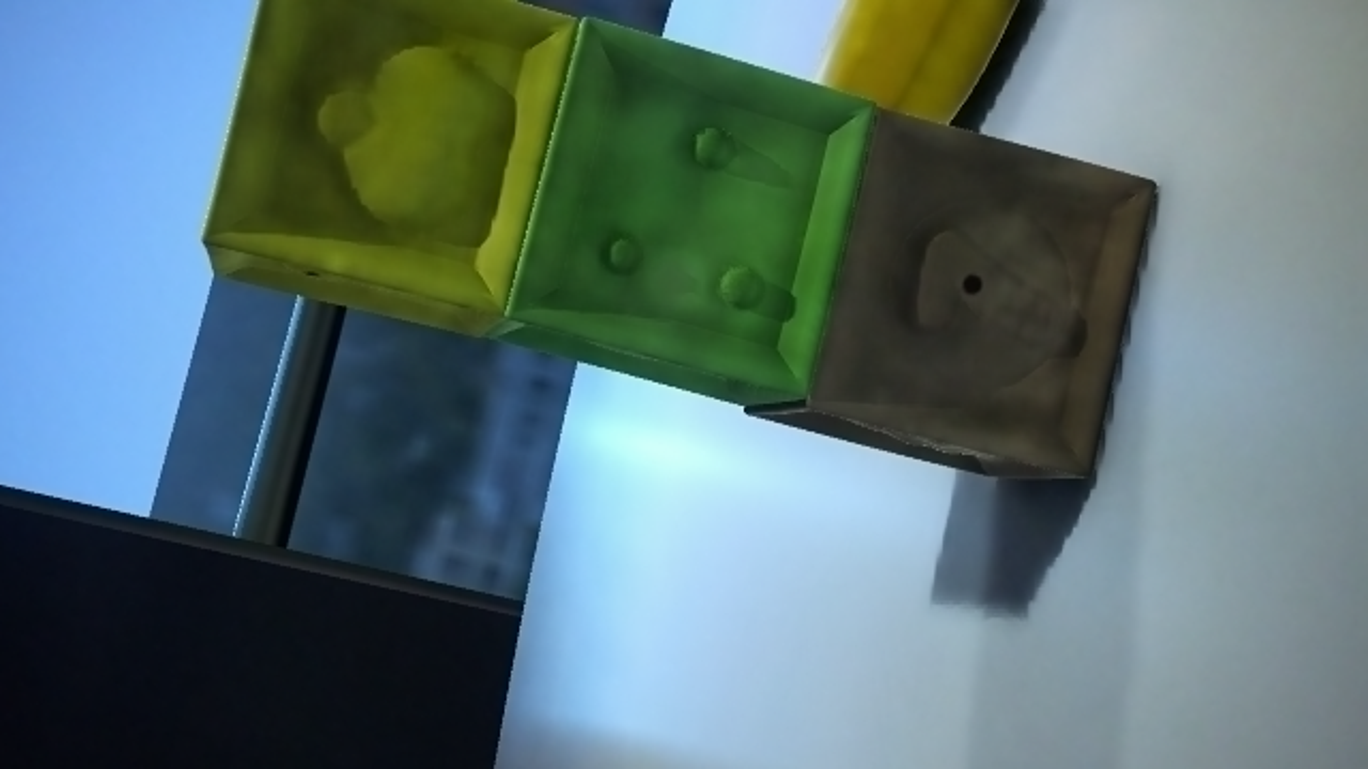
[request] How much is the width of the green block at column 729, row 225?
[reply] 0.054 metres
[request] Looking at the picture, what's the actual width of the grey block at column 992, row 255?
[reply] 0.053 metres
